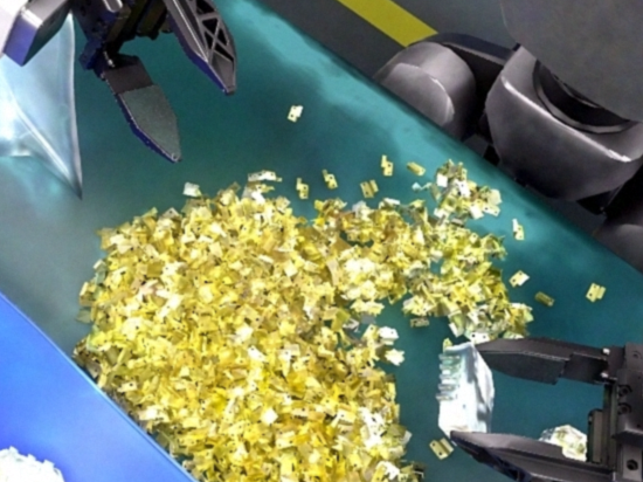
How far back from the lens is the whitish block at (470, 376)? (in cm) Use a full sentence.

The camera is separated from the whitish block at (470, 376) by 51.6 centimeters.

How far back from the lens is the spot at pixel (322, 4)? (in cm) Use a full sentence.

The camera is separated from the spot at pixel (322, 4) by 175.9 centimeters.

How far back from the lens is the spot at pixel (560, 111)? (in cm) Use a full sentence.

The camera is separated from the spot at pixel (560, 111) by 78.7 centimeters.

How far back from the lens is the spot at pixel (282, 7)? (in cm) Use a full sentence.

The camera is separated from the spot at pixel (282, 7) by 174.8 centimeters.

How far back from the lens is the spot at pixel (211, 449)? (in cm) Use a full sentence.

The camera is separated from the spot at pixel (211, 449) by 62.4 centimeters.

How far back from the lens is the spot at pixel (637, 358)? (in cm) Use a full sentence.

The camera is separated from the spot at pixel (637, 358) by 52.1 centimeters.

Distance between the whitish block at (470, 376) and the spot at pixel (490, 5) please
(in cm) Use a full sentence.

Measured in 3D, the distance from the whitish block at (470, 376) to the spot at pixel (490, 5) is 138.2 centimeters.

